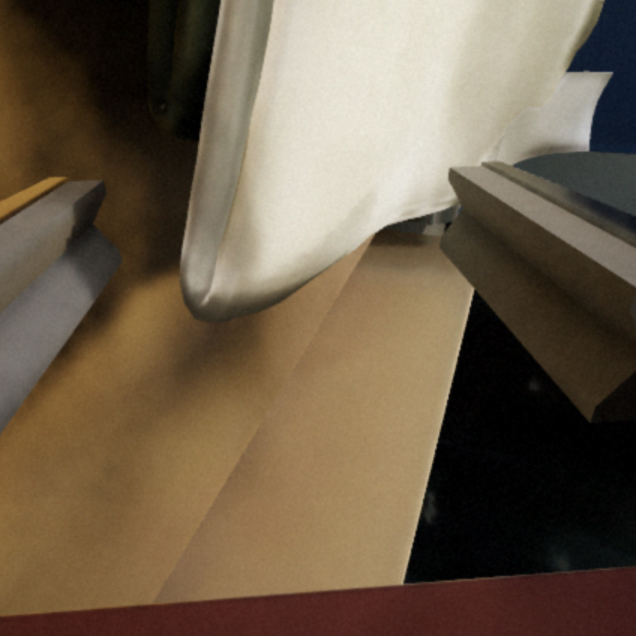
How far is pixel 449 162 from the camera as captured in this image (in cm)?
15.6

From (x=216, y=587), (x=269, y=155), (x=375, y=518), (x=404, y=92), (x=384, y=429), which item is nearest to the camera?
(x=269, y=155)

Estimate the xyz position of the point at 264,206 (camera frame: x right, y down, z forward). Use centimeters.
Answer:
(-0.9, -1.8, 7.5)

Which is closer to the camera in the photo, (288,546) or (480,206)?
(480,206)

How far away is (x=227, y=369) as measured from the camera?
0.727ft

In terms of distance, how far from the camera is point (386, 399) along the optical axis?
38.5 centimetres

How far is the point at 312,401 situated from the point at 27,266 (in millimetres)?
329

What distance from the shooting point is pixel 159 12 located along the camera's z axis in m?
0.082

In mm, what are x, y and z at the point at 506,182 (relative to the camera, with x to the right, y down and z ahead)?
(37, -27, 92)

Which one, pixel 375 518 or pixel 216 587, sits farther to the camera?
pixel 375 518

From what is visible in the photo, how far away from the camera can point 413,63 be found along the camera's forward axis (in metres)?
0.101

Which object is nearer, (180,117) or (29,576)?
(180,117)

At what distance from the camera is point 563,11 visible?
14.3cm

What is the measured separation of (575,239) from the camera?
0.212ft

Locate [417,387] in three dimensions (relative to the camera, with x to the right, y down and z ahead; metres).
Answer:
(0.083, 0.058, 0.393)

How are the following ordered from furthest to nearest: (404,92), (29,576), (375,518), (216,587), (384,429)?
1. (384,429)
2. (375,518)
3. (216,587)
4. (29,576)
5. (404,92)

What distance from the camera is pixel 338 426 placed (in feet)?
1.199

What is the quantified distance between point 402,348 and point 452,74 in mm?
315

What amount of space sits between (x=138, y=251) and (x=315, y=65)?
0.103 metres

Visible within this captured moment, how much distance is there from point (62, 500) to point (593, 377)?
0.146m

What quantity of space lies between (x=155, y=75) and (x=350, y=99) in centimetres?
3.8

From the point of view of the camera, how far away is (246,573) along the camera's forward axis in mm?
282

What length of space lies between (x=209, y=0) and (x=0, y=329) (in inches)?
2.55
